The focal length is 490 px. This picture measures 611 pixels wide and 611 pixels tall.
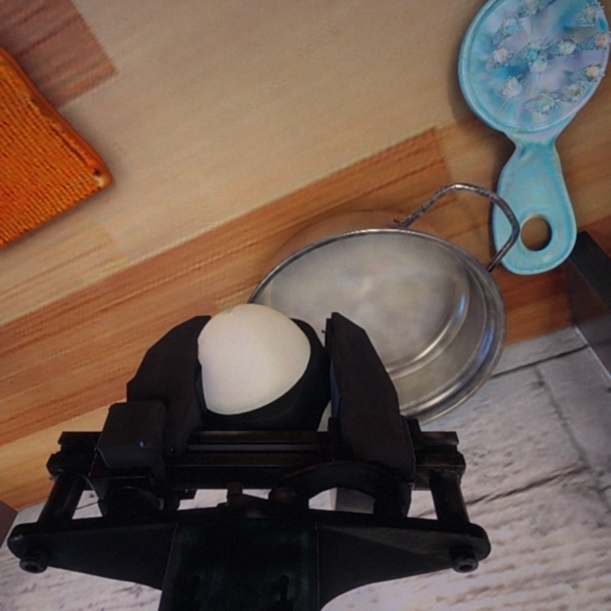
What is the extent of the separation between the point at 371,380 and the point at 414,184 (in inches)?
3.26

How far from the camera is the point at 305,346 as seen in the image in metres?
0.131

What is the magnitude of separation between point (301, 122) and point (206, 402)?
94 mm

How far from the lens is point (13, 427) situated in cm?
25.0

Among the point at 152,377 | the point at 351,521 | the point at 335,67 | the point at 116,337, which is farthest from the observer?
the point at 116,337

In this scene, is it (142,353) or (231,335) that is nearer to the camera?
(231,335)

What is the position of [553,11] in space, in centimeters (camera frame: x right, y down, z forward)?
(6.8, -8.1, 13.5)

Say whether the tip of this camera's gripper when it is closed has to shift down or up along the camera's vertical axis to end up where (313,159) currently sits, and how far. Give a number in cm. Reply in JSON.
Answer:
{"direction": "up", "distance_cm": 6.2}

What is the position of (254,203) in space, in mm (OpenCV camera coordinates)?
(-19, -37, 178)

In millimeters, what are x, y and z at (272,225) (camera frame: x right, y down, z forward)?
(-12, -30, 184)

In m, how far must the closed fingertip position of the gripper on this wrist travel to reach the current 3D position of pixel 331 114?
0.076

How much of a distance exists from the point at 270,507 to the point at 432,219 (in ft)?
0.405

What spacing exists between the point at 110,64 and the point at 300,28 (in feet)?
0.193

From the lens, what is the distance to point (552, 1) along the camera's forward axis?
0.417ft

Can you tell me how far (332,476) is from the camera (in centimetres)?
10.3

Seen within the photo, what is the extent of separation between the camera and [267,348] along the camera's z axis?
0.126 metres

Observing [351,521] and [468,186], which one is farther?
[468,186]

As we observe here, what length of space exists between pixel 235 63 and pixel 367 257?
3.19 inches

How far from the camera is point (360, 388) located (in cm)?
12.1

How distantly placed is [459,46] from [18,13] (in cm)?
13.0

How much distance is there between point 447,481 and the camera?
0.113m

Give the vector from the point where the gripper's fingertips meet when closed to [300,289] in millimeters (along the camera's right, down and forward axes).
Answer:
(9, -18, 43)

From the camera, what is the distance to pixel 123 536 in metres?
0.100

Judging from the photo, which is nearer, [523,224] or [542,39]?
[542,39]

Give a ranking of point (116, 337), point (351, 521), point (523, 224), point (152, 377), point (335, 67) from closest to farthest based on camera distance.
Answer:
point (351, 521)
point (152, 377)
point (335, 67)
point (523, 224)
point (116, 337)

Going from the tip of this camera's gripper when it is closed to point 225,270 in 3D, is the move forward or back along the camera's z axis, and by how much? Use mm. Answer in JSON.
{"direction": "forward", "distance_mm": 40}

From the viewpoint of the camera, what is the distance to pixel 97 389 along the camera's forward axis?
234 mm
